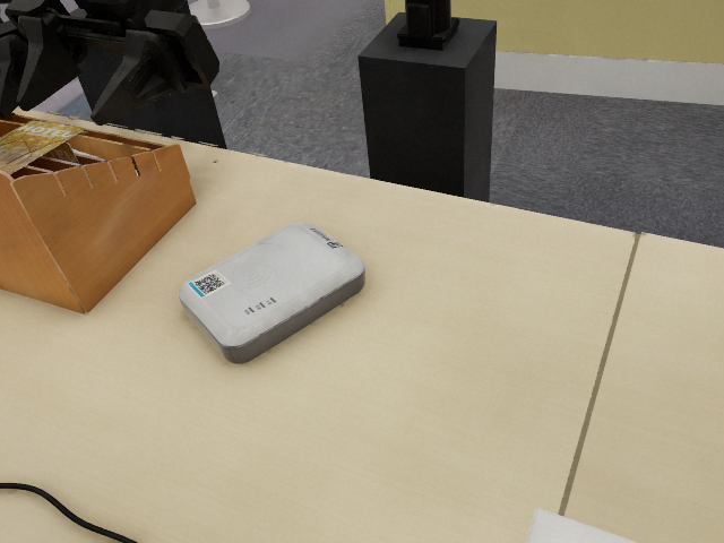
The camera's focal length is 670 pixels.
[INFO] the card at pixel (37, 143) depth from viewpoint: 51 cm
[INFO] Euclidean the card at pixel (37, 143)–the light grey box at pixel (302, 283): 23 cm
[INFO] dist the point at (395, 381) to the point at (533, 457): 10 cm
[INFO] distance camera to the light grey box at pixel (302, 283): 50 cm
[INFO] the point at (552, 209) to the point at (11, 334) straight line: 144 cm
